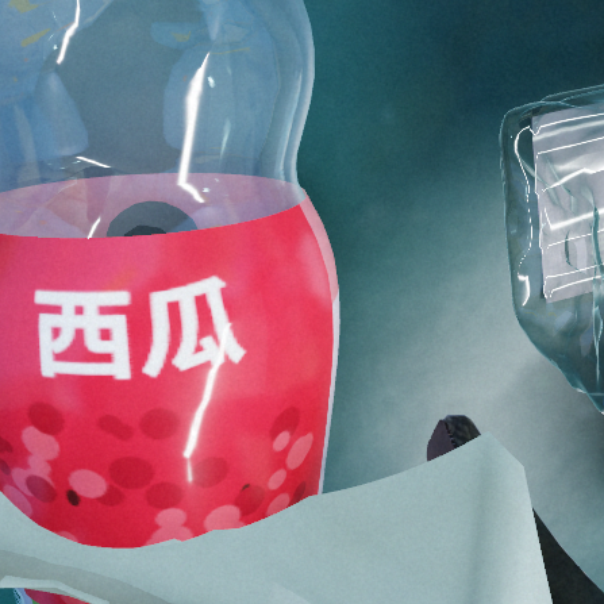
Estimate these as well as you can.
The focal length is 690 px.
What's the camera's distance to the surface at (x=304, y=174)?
Roughly 5.6 in from the viewpoint.
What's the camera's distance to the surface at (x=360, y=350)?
Roughly 6.3 in from the viewpoint.
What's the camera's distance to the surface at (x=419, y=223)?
Roughly 5.9 in from the viewpoint.
